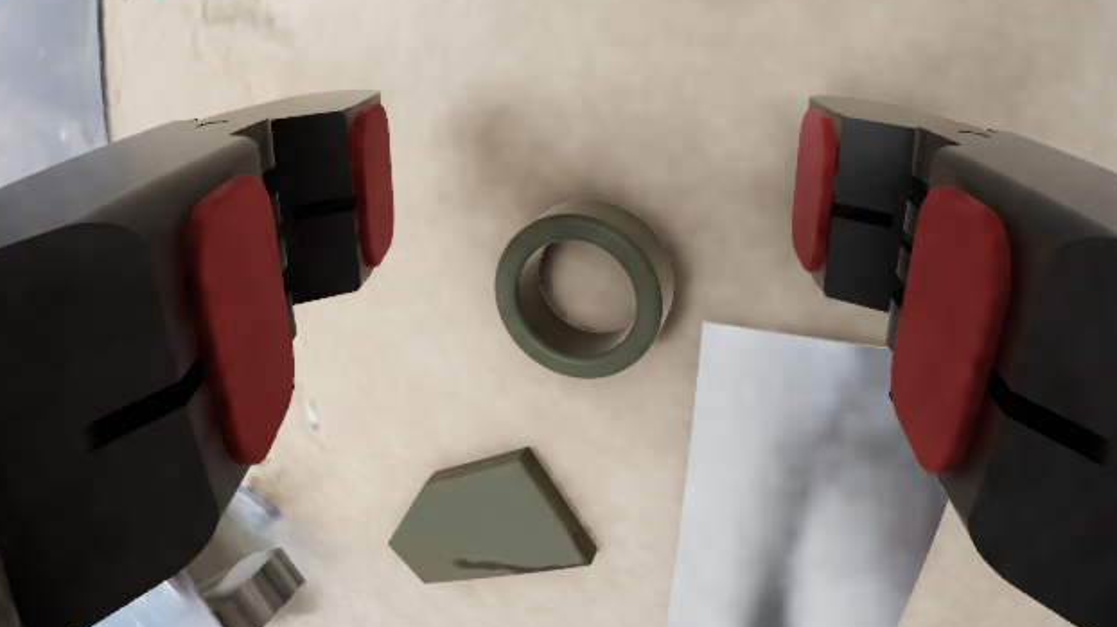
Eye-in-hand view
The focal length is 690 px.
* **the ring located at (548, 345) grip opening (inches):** 2.2
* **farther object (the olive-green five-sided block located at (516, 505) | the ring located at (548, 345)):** olive-green five-sided block
